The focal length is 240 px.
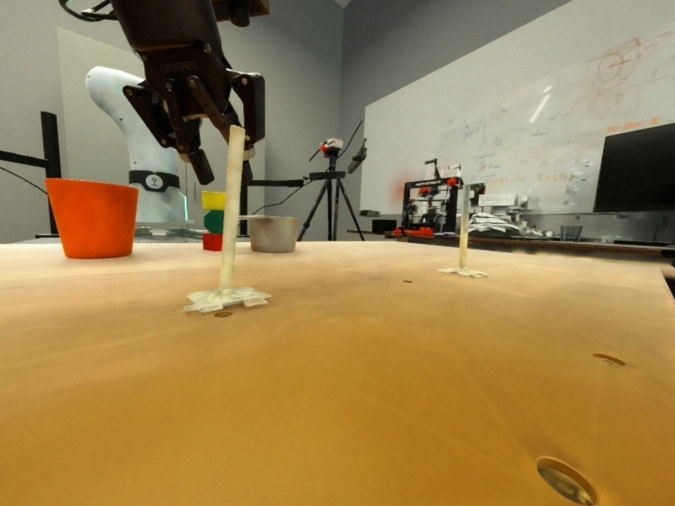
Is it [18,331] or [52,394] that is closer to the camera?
[52,394]

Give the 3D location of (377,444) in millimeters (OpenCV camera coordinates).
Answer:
(9, 44, 54)

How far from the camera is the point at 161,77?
0.723ft

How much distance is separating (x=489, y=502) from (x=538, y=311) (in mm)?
149

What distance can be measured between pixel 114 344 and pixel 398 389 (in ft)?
0.351

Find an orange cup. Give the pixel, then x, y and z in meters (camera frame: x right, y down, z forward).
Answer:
(113, 207), at (-0.251, -0.050, 0.263)

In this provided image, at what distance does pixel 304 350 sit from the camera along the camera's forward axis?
0.093 meters

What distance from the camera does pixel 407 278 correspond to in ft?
0.774

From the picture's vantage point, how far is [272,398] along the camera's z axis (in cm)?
6.7

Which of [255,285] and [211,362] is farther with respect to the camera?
[255,285]

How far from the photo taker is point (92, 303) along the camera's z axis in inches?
5.16

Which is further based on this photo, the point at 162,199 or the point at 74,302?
the point at 162,199

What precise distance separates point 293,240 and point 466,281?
265mm

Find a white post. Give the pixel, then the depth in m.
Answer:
(233, 295), 0.145 m

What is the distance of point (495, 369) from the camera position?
86 millimetres

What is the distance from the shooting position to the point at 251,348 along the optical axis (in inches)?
3.64

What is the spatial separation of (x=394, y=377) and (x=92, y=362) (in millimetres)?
102

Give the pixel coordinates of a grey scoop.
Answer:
[285,233]

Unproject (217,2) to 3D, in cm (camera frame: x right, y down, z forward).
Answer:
(-12.3, -25.6, 24.1)

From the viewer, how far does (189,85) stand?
21.4cm
